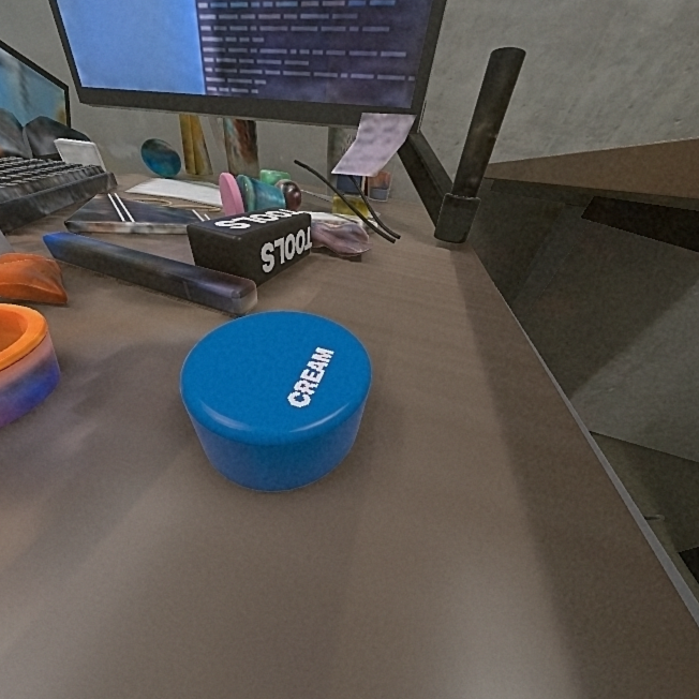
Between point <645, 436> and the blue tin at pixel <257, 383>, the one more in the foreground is the blue tin at pixel <257, 383>.
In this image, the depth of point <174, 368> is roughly 11 centimeters.
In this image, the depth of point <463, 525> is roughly 8 centimeters.
